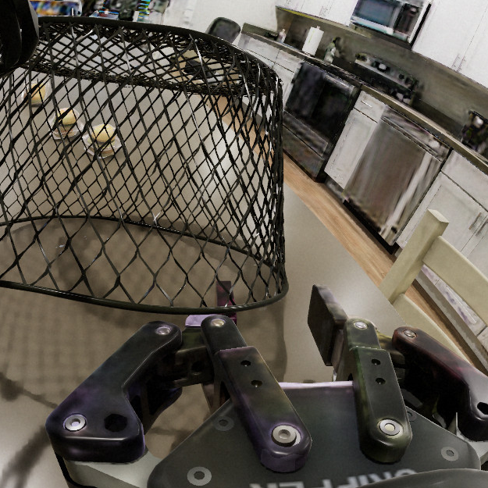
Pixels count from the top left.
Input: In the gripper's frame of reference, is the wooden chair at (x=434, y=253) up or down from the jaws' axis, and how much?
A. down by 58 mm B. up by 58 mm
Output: A.
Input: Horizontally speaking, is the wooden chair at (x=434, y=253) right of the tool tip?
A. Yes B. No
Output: A.
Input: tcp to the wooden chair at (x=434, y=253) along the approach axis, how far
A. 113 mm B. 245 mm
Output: B.
